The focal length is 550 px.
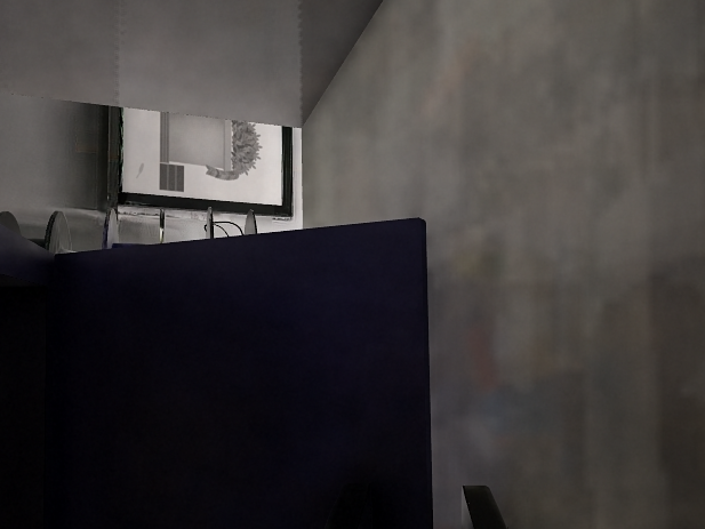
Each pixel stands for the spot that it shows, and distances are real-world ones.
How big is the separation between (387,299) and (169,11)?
0.173m

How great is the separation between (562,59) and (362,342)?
3.14 inches

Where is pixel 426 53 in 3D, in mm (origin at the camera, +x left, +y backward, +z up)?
(-25, -183, 70)

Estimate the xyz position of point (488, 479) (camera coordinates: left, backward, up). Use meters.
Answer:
(-0.036, -0.140, -0.057)

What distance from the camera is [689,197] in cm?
8.4

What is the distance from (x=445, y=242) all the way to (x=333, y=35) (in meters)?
0.133

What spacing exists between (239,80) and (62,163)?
3.000 ft

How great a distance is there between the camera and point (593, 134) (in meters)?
0.106

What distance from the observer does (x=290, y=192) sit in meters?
1.183

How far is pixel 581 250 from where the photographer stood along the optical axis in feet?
0.356

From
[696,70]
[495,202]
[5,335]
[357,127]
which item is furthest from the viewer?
[357,127]

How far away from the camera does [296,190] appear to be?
1204mm

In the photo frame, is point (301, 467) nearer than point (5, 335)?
Yes

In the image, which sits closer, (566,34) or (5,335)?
(566,34)

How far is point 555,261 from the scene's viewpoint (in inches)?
4.58

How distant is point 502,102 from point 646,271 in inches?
2.54

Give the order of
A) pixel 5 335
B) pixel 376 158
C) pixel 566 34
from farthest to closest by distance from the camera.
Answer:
1. pixel 376 158
2. pixel 5 335
3. pixel 566 34

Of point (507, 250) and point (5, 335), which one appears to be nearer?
point (507, 250)

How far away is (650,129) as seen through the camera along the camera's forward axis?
92 mm

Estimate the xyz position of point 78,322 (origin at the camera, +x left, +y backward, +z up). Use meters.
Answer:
(0.089, -0.192, -0.019)

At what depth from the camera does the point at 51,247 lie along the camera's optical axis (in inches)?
31.60

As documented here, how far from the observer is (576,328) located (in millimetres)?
109

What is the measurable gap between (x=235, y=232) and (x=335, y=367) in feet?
3.422
